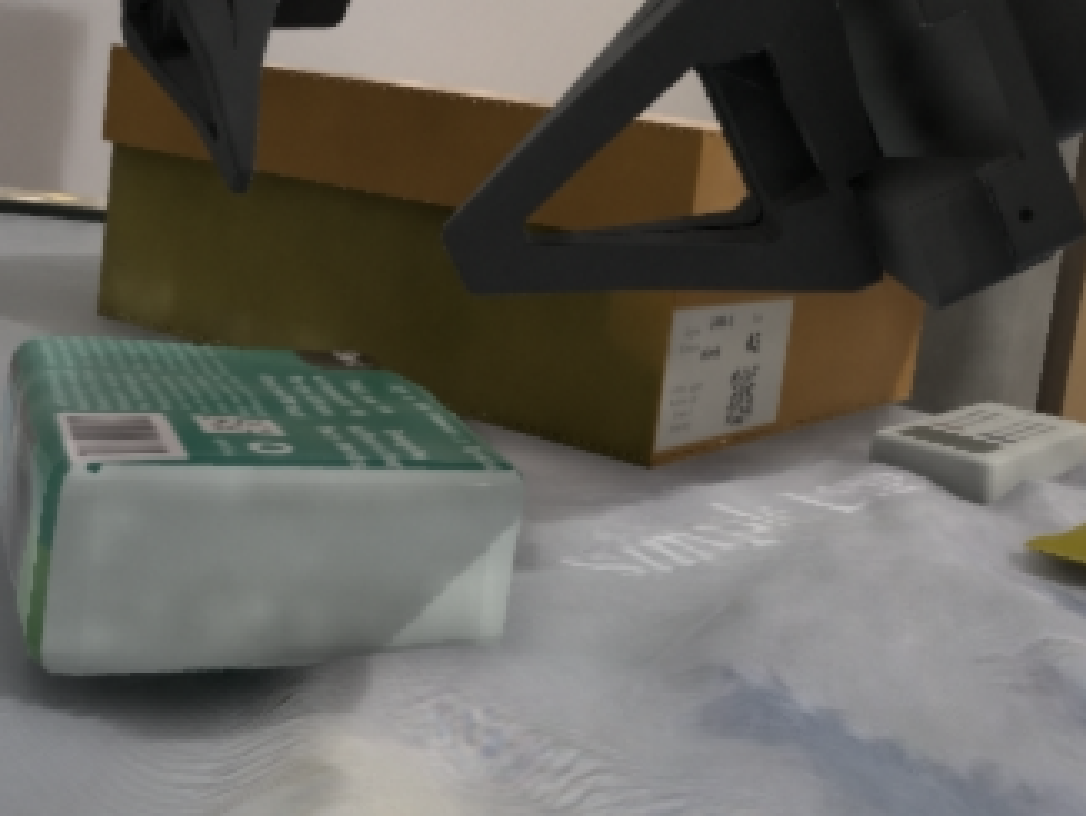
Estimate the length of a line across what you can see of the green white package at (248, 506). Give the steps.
Real span ≈ 11.2 cm
Edges: (0, 506), (522, 506)
Span in pixels = 522 - 0 = 522 px
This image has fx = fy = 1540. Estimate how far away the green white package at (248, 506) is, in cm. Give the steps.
Depth = focal length · real span / span in pixels = 1540 · 11.2 / 522 = 33.0 cm
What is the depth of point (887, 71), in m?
0.315
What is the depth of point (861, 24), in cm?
31.9
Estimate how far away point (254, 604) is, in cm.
30.1
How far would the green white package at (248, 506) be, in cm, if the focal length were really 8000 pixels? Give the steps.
Depth = focal length · real span / span in pixels = 8000 · 11.2 / 522 = 171.6 cm
